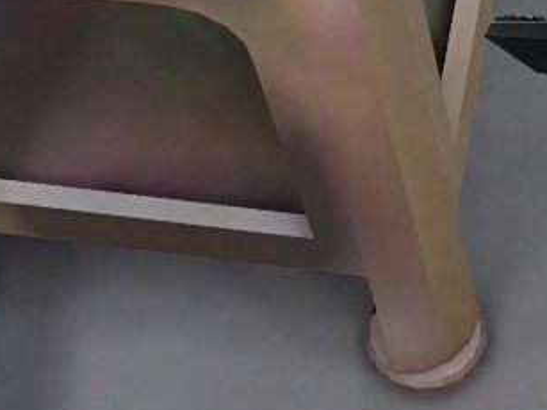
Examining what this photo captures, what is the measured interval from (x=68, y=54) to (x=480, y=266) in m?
0.279

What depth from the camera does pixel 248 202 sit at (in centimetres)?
215.8

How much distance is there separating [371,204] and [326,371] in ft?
0.652

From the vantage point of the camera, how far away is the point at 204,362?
225.5 centimetres

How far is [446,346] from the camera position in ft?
7.251

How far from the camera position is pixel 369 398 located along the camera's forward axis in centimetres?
223.4

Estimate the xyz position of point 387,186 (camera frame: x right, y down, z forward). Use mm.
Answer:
(62, -10, 2065)

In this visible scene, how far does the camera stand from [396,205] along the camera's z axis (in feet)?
6.832

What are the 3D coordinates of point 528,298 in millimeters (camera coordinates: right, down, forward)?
(152, 56, 2254)

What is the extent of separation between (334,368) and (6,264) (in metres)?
0.214

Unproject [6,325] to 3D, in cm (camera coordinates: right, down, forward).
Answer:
(-16.1, 7.2, 227.9)

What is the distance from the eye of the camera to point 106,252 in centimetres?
229.5

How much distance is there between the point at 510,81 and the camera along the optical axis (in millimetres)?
2323

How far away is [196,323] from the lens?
7.439 ft

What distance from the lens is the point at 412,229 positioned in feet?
6.907

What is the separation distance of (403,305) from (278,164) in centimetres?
10.8
